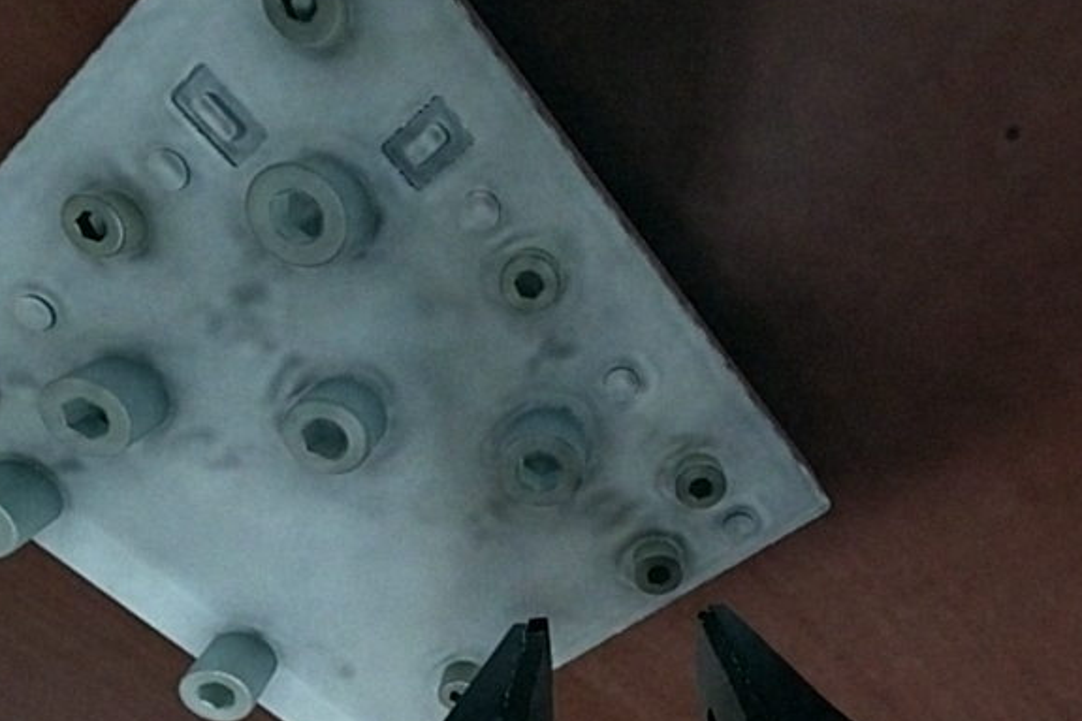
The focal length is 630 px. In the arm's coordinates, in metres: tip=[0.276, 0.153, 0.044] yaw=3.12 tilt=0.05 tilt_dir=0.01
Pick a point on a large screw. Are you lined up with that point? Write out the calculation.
Large screw: at (533, 460)
Where the gripper would land: (622, 577)
Offset right in the image ≈ -0.012 m
Offset up in the image ≈ 0.027 m
Image right, in the arm's axes = (cos(yaw), sin(yaw)) = (cos(3.12), sin(3.12)) = (-1.000, 0.022)
Image up, in the arm's axes = (-sin(yaw), cos(yaw)) = (-0.022, -1.000)
Move = offset right × image right + offset up × image up = -0.012 × (-1.000, 0.022) + 0.027 × (-0.022, -1.000) = (0.011, -0.027) m
New position = tip + move = (0.276, 0.153) + (0.011, -0.027) = (0.287, 0.126) m
Distance to move = √(0.011² + (-0.027)²) = 0.029 m
Lined up (within 0.02 m)? 0.029 ≥ 0.02, so no
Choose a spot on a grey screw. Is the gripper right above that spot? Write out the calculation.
Grey screw: at (113, 232)
Where the gripper would land: (622, 577)
Offset right in the image ≈ -0.062 m
Offset up in the image ≈ 0.063 m
Image right, in the arm's axes = (cos(yaw), sin(yaw)) = (cos(3.12), sin(3.12)) = (-1.000, 0.022)
Image up, in the arm's axes = (-sin(yaw), cos(yaw)) = (-0.022, -1.000)
Move = offset right × image right + offset up × image up = -0.062 × (-1.000, 0.022) + 0.063 × (-0.022, -1.000) = (0.061, -0.064) m
New position = tip + move = (0.276, 0.153) + (0.061, -0.064) = (0.337, 0.089) m
Distance to move = √(0.061² + (-0.064)²) = 0.088 m
Lined up (within 0.02 m)? 0.088 ≥ 0.02, so no
